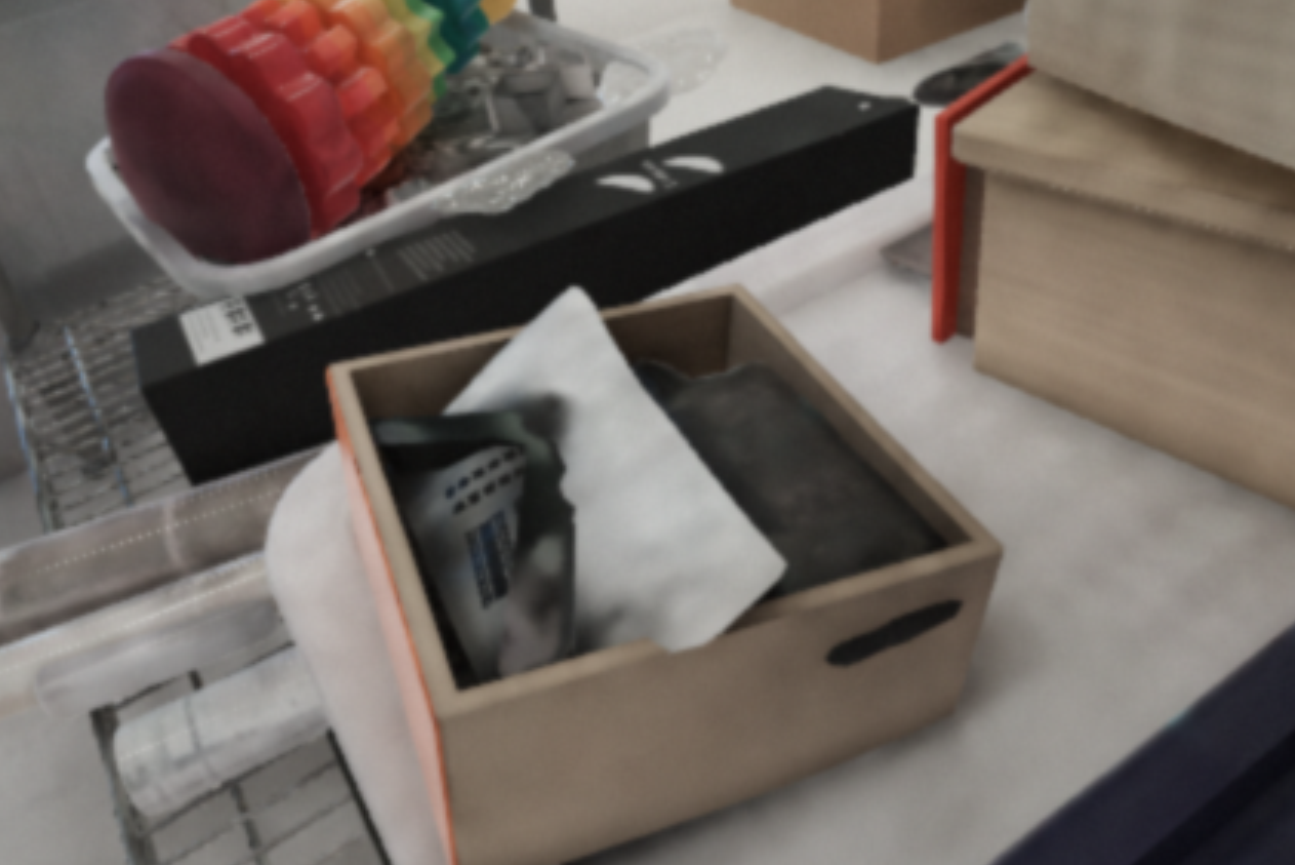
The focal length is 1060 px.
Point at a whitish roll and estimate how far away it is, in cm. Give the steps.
Pixel: (207, 731)
Endpoints: (197, 690), (237, 775)
Span in the image = sqrt((237 - 197)^2 + (775 - 690)^2) = 94 px
Real span: about 4.0 cm
Depth = focal length * real span / span in the image = 1060 * 4.0 / 94 = 45.1 cm
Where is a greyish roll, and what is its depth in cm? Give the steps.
Pixel: (216, 626)
Endpoints: (108, 606), (138, 689)
Span in the image = sqrt((138 - 108)^2 + (689 - 606)^2) = 88 px
Real span: about 4.3 cm
Depth = focal length * real span / span in the image = 1060 * 4.3 / 88 = 51.8 cm
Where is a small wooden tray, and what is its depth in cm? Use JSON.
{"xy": [527, 737], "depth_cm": 21.3}
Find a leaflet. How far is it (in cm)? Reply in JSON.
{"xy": [669, 580], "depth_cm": 22.3}
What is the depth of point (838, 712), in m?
0.249
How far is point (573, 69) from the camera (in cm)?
71.7
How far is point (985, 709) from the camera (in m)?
0.269
